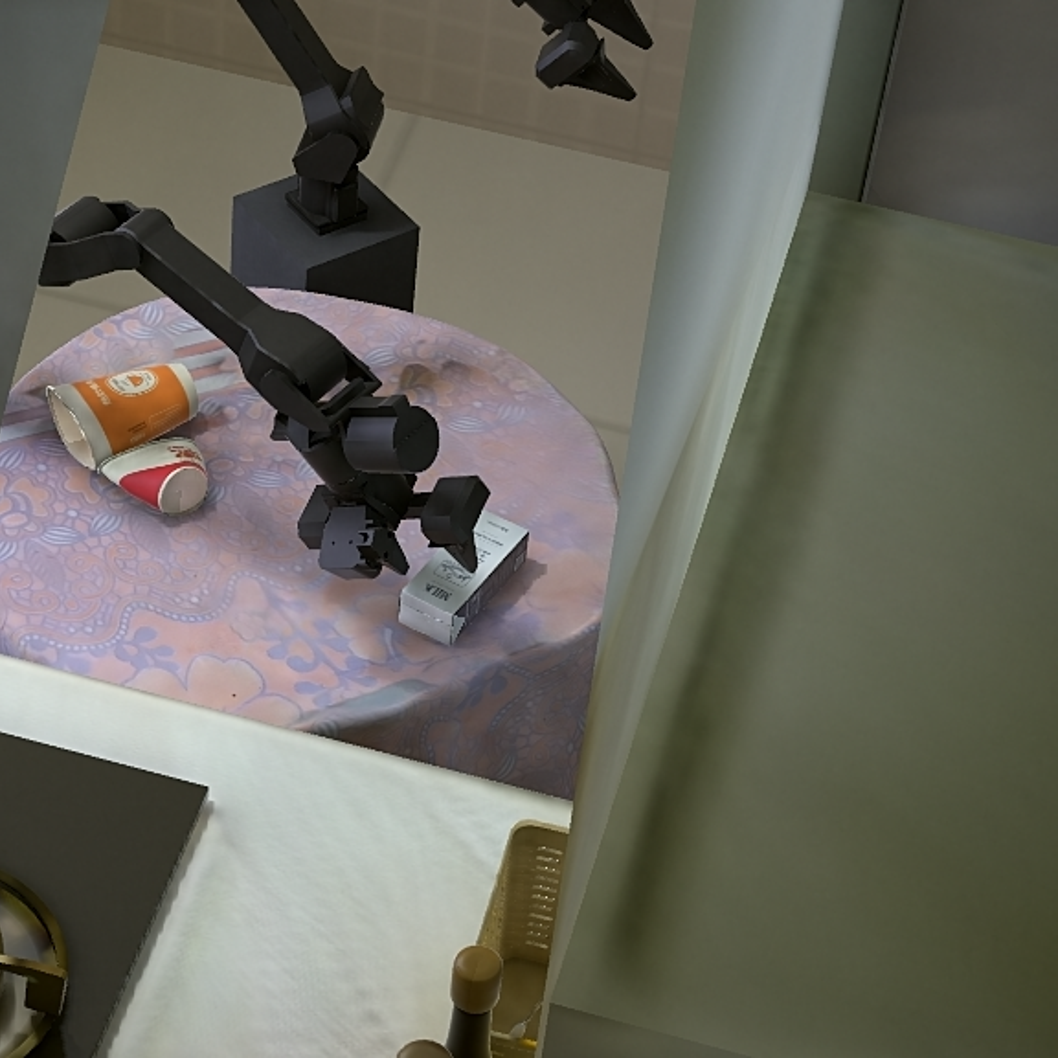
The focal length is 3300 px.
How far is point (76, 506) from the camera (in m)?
3.062
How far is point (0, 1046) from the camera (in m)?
2.465
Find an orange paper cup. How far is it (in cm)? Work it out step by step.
Pixel: (96, 436)
Opposite edges: (58, 430), (198, 402)
Span in pixels = √((198 − 58)² + (430 − 402)²) = 143 px
Real span ≈ 13.5 cm
Distance from the camera = focal length × real span ÷ span in pixels = 3300 × 13.5 ÷ 143 = 311.5 cm
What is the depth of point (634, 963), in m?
1.920
